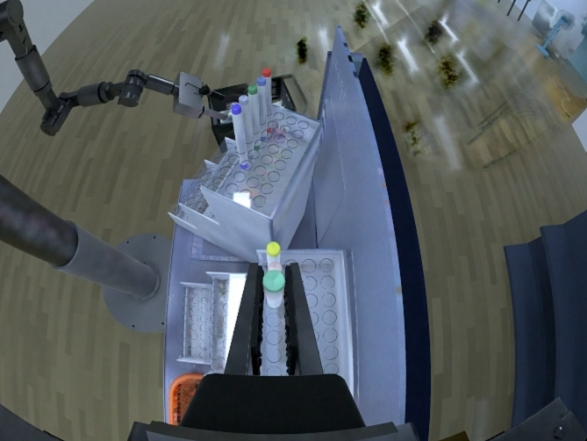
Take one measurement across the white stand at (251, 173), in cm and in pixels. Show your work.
Actual size ≈ 18.6 cm
Opposite edges: (212, 154), (306, 201)
Size in the image = √((306 - 212)² + (201 - 154)²) = 105 px
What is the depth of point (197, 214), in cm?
41.0
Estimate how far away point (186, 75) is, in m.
0.816
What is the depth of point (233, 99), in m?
1.844
